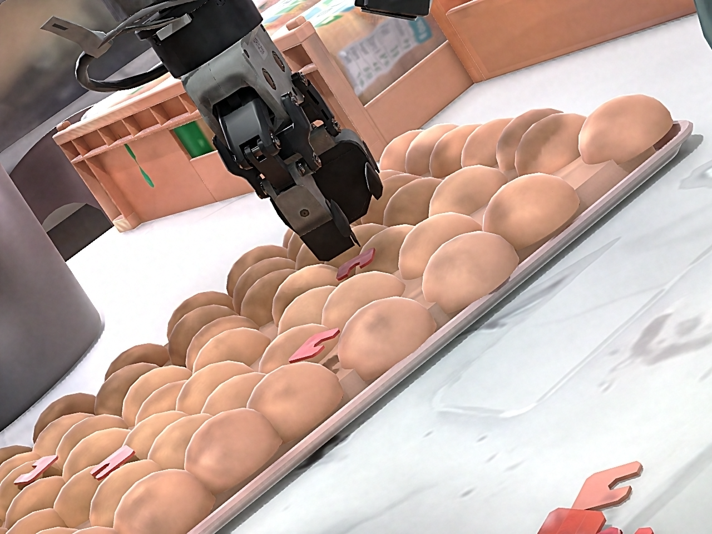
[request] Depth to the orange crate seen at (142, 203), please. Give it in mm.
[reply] 1651mm
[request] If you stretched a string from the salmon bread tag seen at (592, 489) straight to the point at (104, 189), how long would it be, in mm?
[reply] 1139mm
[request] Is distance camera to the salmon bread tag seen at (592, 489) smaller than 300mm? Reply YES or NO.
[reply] NO
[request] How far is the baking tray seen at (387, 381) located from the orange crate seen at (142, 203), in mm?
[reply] 897mm
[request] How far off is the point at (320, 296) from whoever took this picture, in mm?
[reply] 905mm
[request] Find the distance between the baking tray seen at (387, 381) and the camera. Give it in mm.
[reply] 790mm
